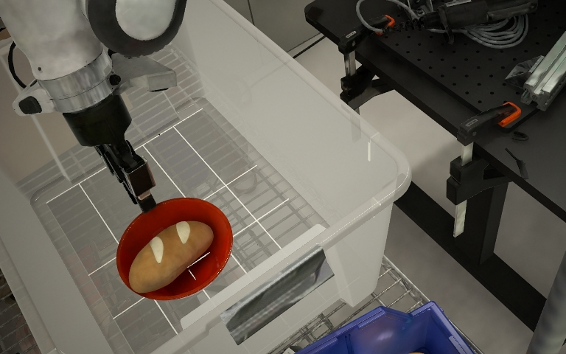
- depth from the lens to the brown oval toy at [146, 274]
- 81.4 centimeters
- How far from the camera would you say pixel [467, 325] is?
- 153.6 centimeters
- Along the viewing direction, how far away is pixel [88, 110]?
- 79.0 centimeters
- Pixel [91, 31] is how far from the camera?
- 76.0 centimeters
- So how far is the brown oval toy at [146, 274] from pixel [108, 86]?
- 23.9 centimeters
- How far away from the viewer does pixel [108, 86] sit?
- 78.0 centimeters
